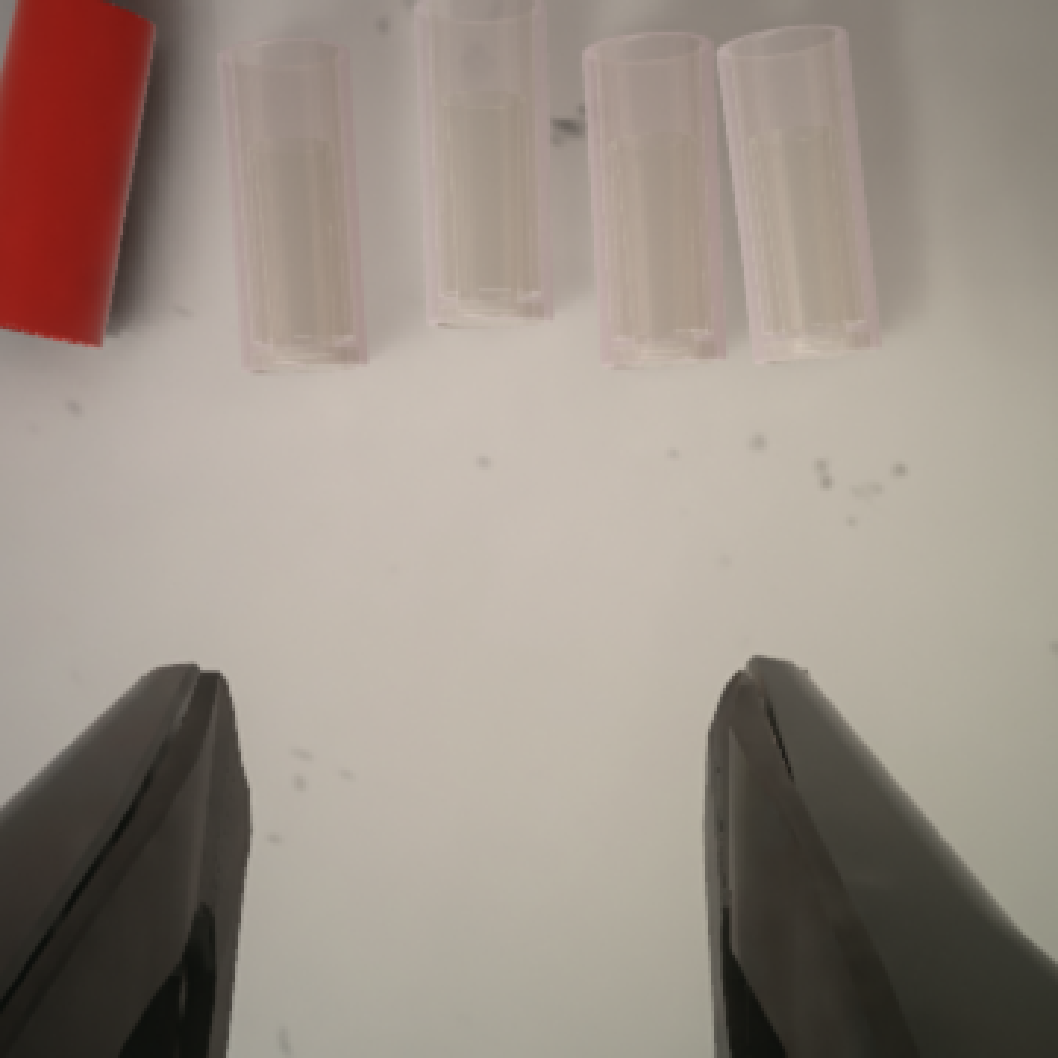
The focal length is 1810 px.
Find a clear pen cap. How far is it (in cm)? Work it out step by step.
Pixel: (639, 133)
Edge pixels: (646, 32), (663, 367)
Apparent span = √((663 − 646)² + (367 − 32)²) = 335 px
Actual span ≈ 3.7 cm
Depth = focal length × actual span / apparent span = 1810 × 3.7 / 335 = 20.0 cm
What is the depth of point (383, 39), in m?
0.217
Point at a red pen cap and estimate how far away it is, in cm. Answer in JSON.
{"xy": [77, 130], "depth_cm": 20.1}
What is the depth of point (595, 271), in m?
0.218
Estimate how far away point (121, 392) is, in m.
0.218
